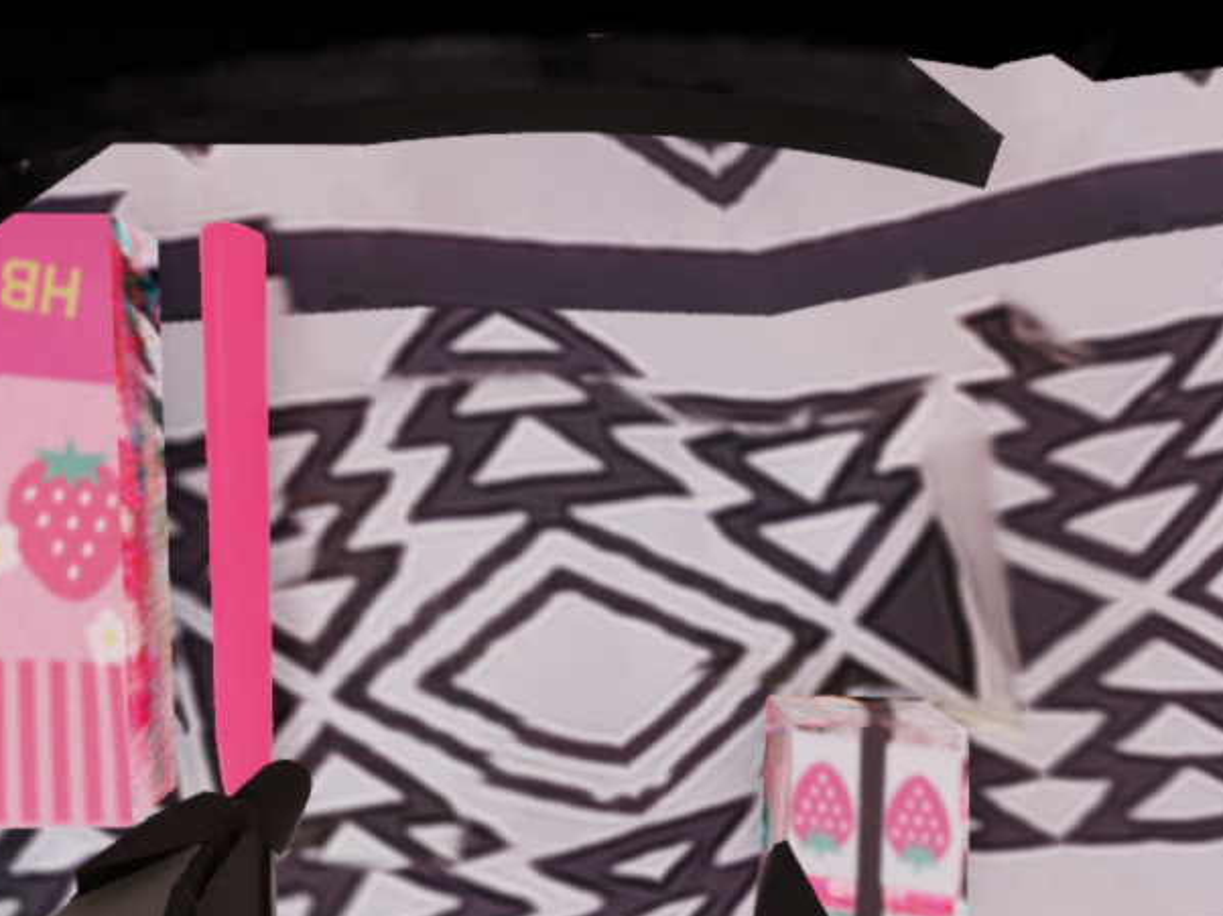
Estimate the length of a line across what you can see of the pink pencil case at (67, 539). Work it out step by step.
Actual size ≈ 17.0 cm
Edges: (56, 213), (78, 826)
Apparent size = √((78 - 56)² + (826 - 213)²) = 613 px
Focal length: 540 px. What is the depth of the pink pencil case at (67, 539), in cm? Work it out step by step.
Depth = focal length × actual size / apparent size = 540 × 17.0 / 613 = 15.0 cm
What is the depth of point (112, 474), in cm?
14.8
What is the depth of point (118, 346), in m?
0.147
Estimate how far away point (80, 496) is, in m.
0.148
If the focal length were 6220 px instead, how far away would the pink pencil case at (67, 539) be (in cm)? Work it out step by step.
Depth = focal length × actual size / apparent size = 6220 × 17.0 / 613 = 172.5 cm
